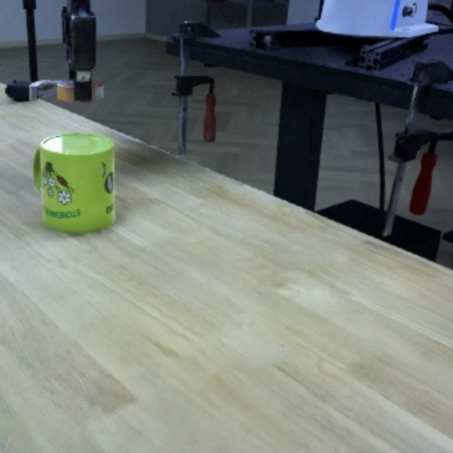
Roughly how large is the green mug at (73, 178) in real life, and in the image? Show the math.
Real span ≈ 12.2 cm
Endpoints: (73, 133), (73, 232)
Span in pixels = 232 − 133 = 99 px
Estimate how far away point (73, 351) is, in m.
0.53
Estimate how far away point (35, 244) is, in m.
0.71
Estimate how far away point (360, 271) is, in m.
0.67
